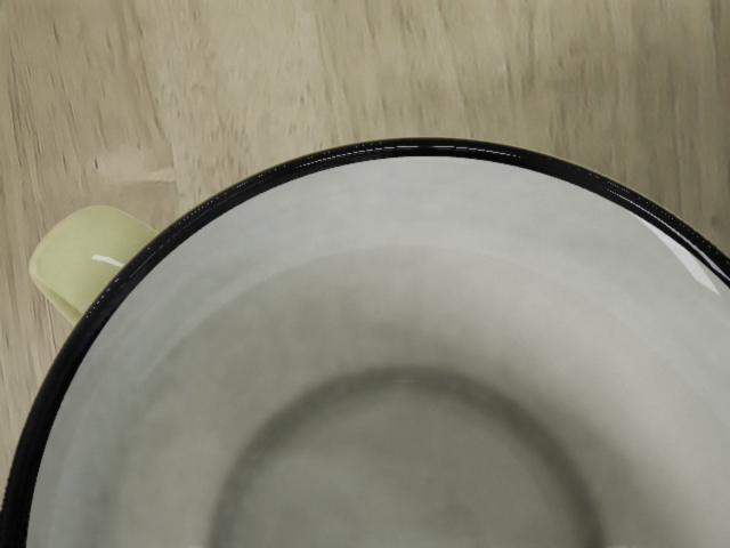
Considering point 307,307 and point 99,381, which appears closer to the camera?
point 99,381

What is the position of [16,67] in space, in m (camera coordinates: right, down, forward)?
(-0.111, -0.066, 0.234)

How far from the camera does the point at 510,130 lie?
196mm

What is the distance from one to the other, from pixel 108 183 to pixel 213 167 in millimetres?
36

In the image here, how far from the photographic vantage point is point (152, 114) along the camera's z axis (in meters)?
0.223

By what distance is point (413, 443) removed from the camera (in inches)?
6.20

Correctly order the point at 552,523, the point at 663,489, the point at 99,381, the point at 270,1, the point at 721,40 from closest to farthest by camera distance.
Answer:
1. the point at 99,381
2. the point at 663,489
3. the point at 552,523
4. the point at 721,40
5. the point at 270,1

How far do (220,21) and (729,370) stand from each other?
17.4 cm

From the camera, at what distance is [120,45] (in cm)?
22.4

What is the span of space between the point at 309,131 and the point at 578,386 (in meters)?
0.114

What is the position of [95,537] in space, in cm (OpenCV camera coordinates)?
(-3.2, 3.1, 8.6)

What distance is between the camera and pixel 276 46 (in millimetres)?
211

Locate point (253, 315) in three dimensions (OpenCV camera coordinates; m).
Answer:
(-0.017, 0.006, 0.112)

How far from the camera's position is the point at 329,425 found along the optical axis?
6.27 inches

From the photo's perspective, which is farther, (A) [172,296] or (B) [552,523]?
(B) [552,523]

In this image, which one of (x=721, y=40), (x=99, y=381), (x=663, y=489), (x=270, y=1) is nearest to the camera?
(x=99, y=381)

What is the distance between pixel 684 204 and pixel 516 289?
0.092 meters

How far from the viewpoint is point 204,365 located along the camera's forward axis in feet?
0.359

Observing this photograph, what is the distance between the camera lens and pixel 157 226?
22.5 centimetres

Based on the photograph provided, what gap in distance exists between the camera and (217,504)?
14.7cm

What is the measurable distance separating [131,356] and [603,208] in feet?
0.211

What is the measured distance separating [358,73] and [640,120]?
0.077 m

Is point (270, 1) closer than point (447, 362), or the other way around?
point (447, 362)
